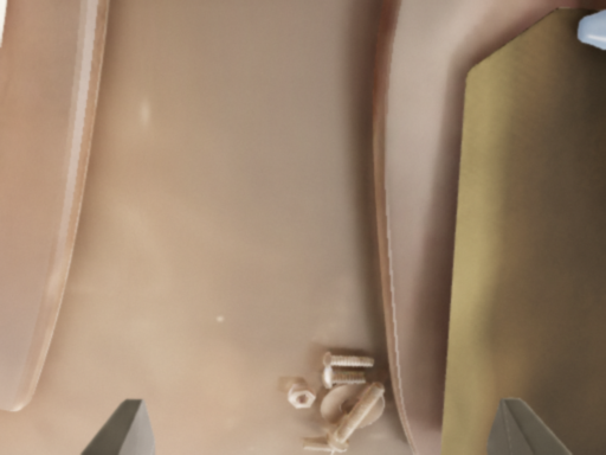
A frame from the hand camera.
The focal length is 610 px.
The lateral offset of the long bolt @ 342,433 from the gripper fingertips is 1 cm to the right.
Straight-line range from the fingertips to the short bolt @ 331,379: 11 cm.
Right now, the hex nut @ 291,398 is 11 cm from the gripper tips.
